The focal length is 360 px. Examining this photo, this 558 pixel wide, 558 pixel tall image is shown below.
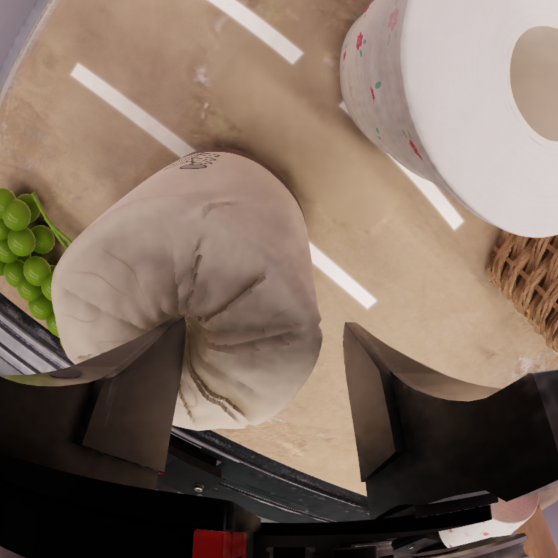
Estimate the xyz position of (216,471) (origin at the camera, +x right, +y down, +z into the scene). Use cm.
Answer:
(-6.8, 20.6, 34.1)

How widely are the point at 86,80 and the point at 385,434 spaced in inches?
9.66

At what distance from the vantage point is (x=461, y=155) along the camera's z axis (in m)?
0.091

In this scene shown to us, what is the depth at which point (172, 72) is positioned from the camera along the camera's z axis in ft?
0.596

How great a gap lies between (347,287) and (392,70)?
6.98 inches

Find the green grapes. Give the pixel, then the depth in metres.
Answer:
(12, 217), 0.185 metres

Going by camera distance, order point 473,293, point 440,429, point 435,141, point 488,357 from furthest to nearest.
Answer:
point 488,357 → point 473,293 → point 435,141 → point 440,429

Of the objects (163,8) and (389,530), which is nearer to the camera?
(389,530)

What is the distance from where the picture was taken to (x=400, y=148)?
0.118 metres

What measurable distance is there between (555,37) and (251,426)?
0.365 meters

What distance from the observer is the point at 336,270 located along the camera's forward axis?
0.245 meters

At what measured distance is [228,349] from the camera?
13.0cm

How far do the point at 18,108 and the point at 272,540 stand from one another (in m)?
0.283

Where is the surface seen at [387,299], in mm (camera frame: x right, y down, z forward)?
(81, 16, 257)

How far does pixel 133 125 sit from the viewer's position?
0.646 ft

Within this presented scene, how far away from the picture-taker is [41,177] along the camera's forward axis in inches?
8.31

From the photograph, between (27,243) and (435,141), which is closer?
(435,141)

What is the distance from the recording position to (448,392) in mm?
63

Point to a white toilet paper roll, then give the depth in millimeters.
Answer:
(506, 88), 79 millimeters
